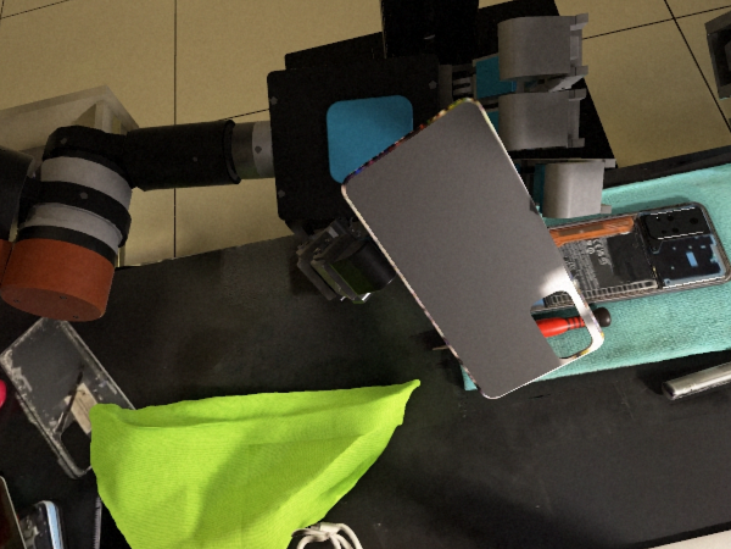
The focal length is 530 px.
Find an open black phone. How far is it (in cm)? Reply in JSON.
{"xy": [608, 245], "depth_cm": 42.1}
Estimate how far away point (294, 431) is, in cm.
42.0
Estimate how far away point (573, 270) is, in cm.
41.9
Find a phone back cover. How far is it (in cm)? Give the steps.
Location: (452, 226)
Endpoints: (408, 288), (540, 216)
Size in the image = √((540 − 408)² + (288 − 216)²) = 150 px
Real size ≈ 7.1 cm
Distance = focal length × real size ÷ size in the image = 530 × 7.1 ÷ 150 = 25.1 cm
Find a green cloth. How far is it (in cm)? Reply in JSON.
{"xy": [222, 487], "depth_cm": 42.1}
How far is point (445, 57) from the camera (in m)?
0.92
